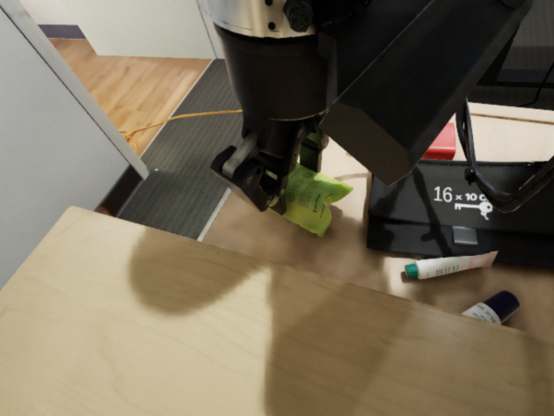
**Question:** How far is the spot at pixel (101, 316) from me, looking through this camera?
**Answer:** 22.2cm

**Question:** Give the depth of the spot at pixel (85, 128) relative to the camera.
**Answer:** 108.8cm

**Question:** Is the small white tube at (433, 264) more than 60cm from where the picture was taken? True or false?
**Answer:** False

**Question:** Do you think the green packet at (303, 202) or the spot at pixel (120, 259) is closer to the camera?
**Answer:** The spot at pixel (120, 259)

